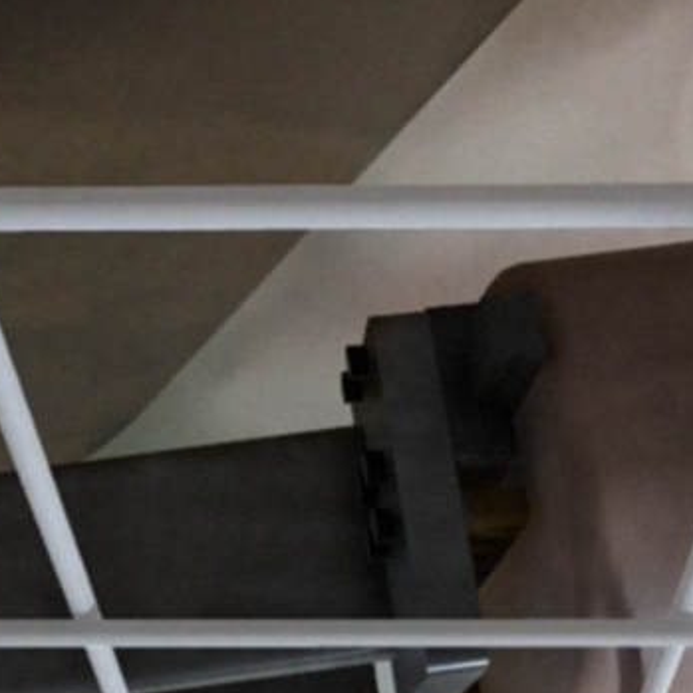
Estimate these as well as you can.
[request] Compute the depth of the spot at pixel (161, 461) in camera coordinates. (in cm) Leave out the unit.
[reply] 15.7
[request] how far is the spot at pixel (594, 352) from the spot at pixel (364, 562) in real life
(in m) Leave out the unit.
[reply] 0.038
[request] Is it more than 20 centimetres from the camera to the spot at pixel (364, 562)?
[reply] no
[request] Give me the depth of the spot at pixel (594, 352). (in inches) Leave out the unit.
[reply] 5.2
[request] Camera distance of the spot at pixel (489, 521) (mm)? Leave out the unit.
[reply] 141
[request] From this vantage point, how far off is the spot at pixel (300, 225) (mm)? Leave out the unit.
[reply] 74
